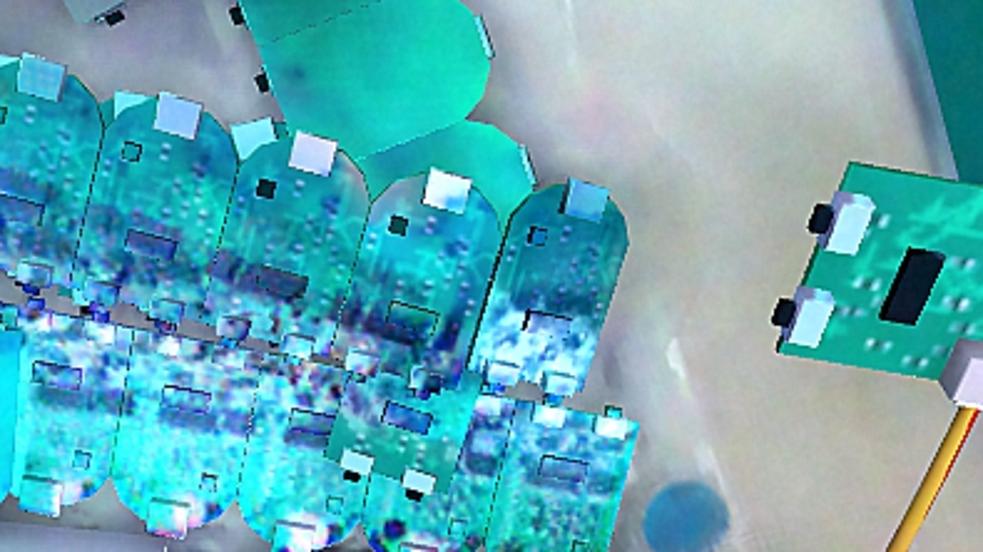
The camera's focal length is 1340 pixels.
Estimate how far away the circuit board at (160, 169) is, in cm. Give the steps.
True size ≈ 3.9 cm
Endpoints: (124, 303), (180, 97)
Apparent size = √((180 - 124)² + (303 - 97)²) = 213 px
Distance = focal length × true size / apparent size = 1340 × 3.9 / 213 = 24.5 cm
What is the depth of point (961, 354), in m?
0.153
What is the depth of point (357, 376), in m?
0.244
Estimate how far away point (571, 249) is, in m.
0.245
